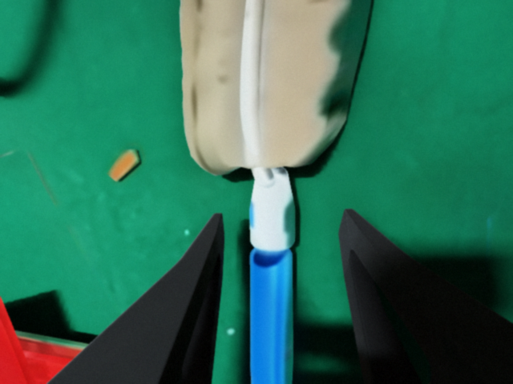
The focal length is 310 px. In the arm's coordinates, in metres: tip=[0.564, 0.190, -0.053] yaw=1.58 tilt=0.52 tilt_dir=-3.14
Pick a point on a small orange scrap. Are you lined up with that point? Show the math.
Small orange scrap: at (123, 163)
Where the gripper would land: (279, 215)
Offset right in the picture ≈ -0.069 m
Offset up in the picture ≈ 0.021 m
Picture right, in the arm's axes = (cos(yaw), sin(yaw)) = (cos(1.58), sin(1.58)) = (-0.009, 1.000)
Picture up, in the arm's axes = (-sin(yaw), cos(yaw)) = (-1.000, -0.009)
Move = offset right * picture right + offset up * picture up = -0.069 * (-0.009, 1.000) + 0.021 * (-1.000, -0.009) = (-0.020, -0.069) m
Target = tip + move = (0.564, 0.190) + (-0.020, -0.069) = (0.544, 0.121) m
Length of the move = sqrt((-0.020)^2 + (-0.069)^2) = 0.072 m
Lined up (within 0.02 m)? 0.072 >= 0.02, so no
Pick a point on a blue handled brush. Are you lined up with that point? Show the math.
Blue handled brush: at (274, 55)
Where the gripper would land: (279, 215)
Offset right in the picture ≈ -0.003 m
Offset up in the picture ≈ 0.060 m
Picture right, in the arm's axes = (cos(yaw), sin(yaw)) = (cos(1.58), sin(1.58)) = (-0.009, 1.000)
Picture up, in the arm's axes = (-sin(yaw), cos(yaw)) = (-1.000, -0.009)
Move = offset right * picture right + offset up * picture up = -0.003 * (-0.009, 1.000) + 0.060 * (-1.000, -0.009) = (-0.060, -0.004) m
Target = tip + move = (0.564, 0.190) + (-0.060, -0.004) = (0.504, 0.186) m
Length of the move = sqrt((-0.060)^2 + (-0.004)^2) = 0.060 m
Lined up (within 0.02 m)? 0.060 >= 0.02, so no
